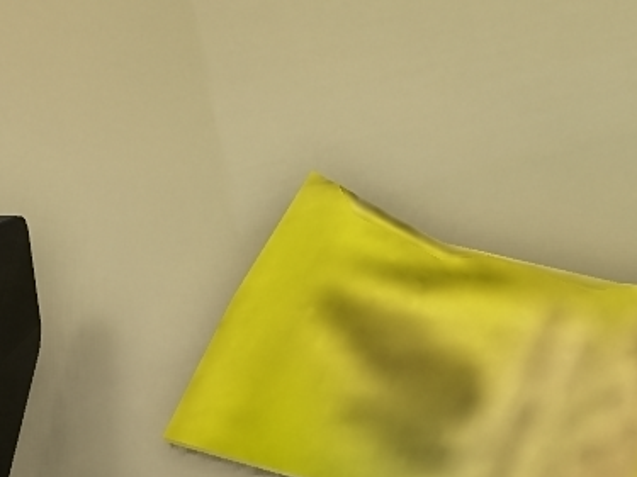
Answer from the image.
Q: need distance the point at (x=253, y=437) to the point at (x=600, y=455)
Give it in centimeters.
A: 3.5
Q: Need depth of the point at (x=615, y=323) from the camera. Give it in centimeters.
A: 13.9
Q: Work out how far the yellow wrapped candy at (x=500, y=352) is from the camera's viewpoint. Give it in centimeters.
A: 13.8
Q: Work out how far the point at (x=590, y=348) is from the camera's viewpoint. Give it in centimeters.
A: 13.8
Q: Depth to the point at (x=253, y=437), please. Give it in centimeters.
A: 14.1
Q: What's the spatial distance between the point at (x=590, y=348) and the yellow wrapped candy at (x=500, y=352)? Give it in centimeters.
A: 0.9
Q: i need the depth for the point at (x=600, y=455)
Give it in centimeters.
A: 13.5
